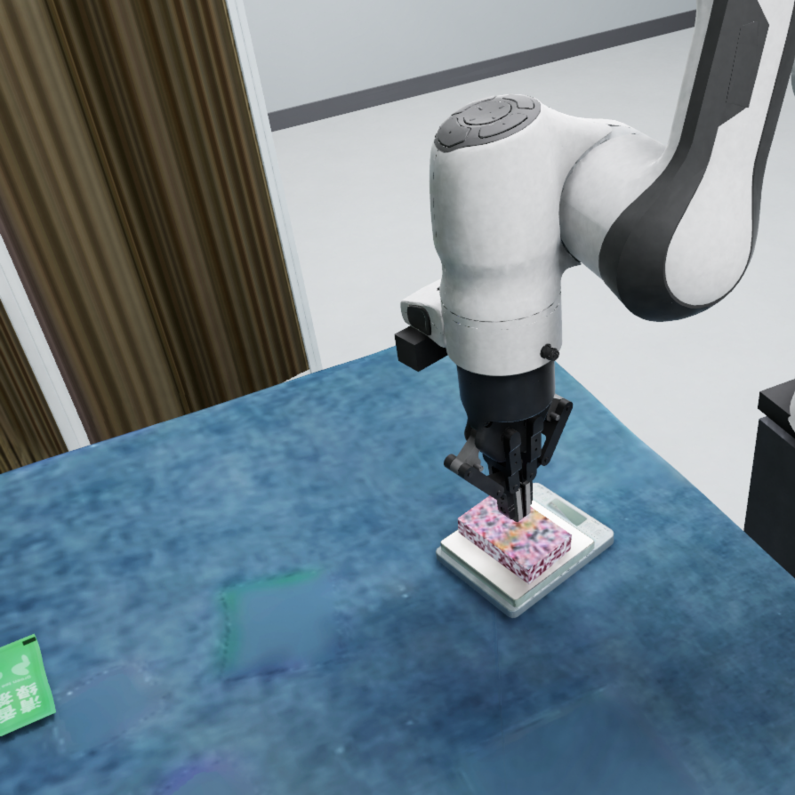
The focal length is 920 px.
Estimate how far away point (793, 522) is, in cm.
96.4
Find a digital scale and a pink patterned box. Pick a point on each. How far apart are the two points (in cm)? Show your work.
Digital scale: at (509, 596), depth ≈ 77.4 cm
Pink patterned box: at (522, 556), depth ≈ 78.4 cm
Gap across the image ≈ 3.4 cm
Depth gap = 78.4 - 77.4 = 1.0 cm
Total distance = √(gap across the image² + depth gap²) = √(3.4² + 1.0²) = 3.5 cm
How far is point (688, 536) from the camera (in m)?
0.835
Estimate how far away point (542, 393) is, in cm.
68.8
